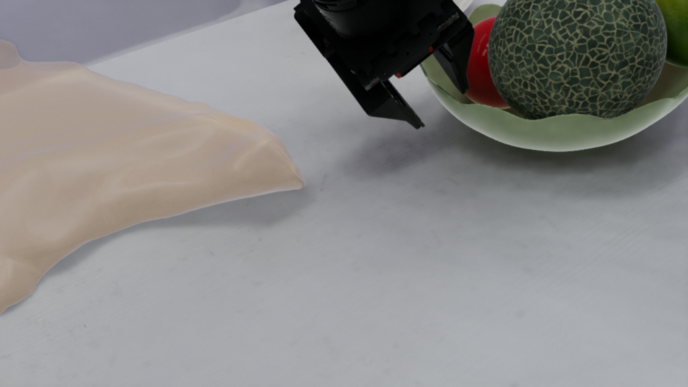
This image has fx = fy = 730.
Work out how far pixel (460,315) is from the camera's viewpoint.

45.3cm

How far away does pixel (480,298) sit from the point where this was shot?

46.3cm

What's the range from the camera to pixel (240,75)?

77.3cm

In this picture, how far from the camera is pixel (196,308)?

48.4cm

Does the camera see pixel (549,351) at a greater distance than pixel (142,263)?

No

